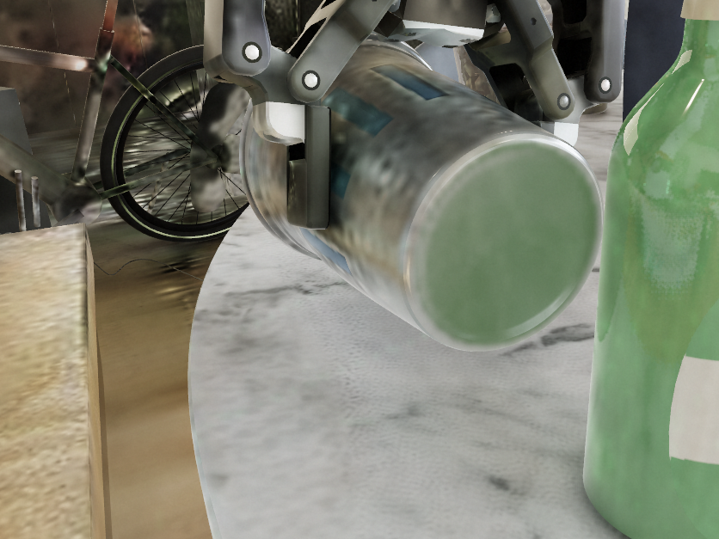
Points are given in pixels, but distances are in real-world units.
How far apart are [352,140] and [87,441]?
0.156 meters

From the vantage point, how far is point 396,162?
0.194 m

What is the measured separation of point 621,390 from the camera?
0.160 m

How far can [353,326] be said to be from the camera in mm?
283

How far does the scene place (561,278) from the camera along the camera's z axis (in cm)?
20.9

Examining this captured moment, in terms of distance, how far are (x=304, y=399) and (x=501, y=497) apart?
0.076 meters

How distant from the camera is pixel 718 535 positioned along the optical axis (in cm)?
15.8

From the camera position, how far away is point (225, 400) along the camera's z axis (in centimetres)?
24.0

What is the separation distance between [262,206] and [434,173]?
0.116 m

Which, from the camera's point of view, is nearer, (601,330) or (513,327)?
(601,330)

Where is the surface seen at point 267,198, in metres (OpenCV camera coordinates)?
(-0.036, -0.028, 0.274)

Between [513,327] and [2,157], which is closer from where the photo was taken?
[513,327]

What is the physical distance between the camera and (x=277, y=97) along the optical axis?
0.684 ft

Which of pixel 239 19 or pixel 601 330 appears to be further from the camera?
pixel 239 19

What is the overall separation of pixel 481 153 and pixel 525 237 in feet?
0.108

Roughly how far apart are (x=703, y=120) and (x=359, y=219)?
9.6 cm

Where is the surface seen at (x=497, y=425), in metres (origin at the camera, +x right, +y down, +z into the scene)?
(0.042, 0.048, 0.217)

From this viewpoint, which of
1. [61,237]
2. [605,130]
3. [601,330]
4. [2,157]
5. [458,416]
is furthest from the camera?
[2,157]

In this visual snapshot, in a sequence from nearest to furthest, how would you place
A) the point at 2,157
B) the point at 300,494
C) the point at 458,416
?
1. the point at 300,494
2. the point at 458,416
3. the point at 2,157

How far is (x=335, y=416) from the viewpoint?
0.227 metres

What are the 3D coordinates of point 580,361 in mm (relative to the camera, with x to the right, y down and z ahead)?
(77, 32, 248)

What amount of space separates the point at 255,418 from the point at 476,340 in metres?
0.077

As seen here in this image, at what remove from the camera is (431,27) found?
224mm
